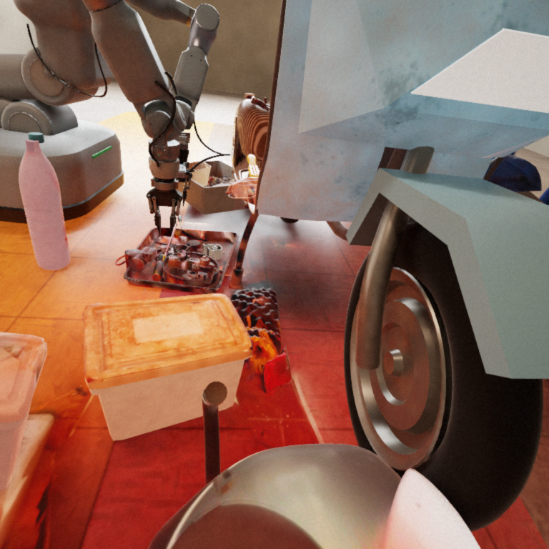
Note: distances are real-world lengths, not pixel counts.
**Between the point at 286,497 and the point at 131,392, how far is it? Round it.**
approx. 28 cm

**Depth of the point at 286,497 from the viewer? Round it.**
approx. 38 cm

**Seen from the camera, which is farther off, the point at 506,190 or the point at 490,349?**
the point at 506,190

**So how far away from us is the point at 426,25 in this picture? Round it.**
approx. 38 cm

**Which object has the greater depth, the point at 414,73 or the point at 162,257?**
the point at 162,257

